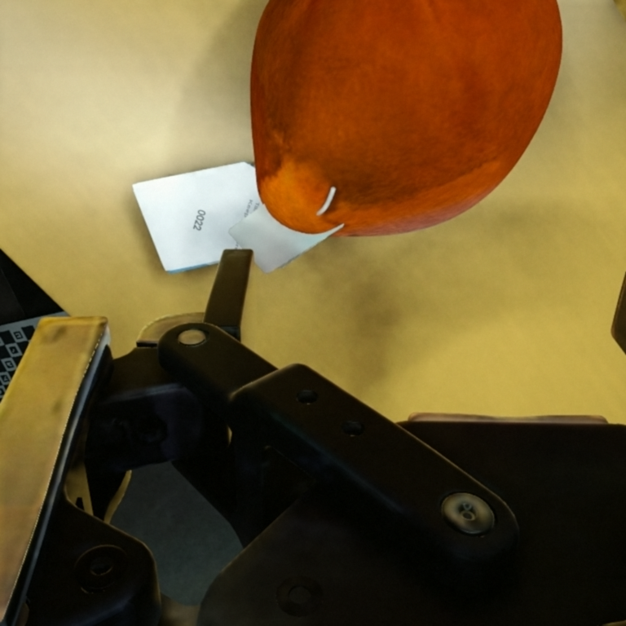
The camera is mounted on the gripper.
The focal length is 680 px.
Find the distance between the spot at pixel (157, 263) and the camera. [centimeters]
About 22.4 cm.
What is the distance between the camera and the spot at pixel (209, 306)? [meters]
0.130 m or so.
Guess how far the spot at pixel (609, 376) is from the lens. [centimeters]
It's about 25.3 cm away.
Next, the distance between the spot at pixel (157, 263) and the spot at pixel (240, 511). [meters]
I get 0.132 m.
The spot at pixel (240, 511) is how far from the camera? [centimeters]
It's 10.8 cm away.
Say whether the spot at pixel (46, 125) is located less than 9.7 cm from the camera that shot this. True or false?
False
